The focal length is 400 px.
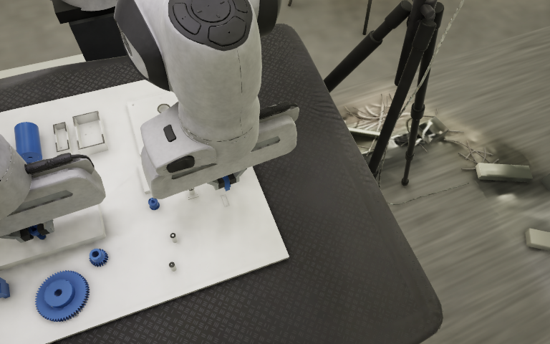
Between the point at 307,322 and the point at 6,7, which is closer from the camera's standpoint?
the point at 307,322

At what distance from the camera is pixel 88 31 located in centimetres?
80.4

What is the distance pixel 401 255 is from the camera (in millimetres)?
582

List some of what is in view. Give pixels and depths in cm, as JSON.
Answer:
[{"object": "light stand", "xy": [420, 44], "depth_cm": 67.9}, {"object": "small blue gear", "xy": [95, 258], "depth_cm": 52.7}, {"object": "large blue gear", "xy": [59, 287], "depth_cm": 50.6}]

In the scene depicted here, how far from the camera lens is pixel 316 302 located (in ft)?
1.78

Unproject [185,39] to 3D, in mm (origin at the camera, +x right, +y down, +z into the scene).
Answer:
(-71, -105, 320)

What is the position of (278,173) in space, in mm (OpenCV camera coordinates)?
(6, 3, 640)

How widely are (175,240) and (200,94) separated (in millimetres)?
268

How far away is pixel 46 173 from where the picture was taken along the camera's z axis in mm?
437

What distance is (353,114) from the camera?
65.65 inches

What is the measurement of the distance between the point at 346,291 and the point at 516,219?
1201 mm

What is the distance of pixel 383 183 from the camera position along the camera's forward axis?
4.951ft

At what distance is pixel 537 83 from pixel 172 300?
193.1 centimetres

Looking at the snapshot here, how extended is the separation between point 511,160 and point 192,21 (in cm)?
162.7

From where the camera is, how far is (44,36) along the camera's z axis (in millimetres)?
1778

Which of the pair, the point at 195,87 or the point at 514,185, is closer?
the point at 195,87

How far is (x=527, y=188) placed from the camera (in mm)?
1538

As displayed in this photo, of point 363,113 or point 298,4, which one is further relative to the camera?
point 298,4
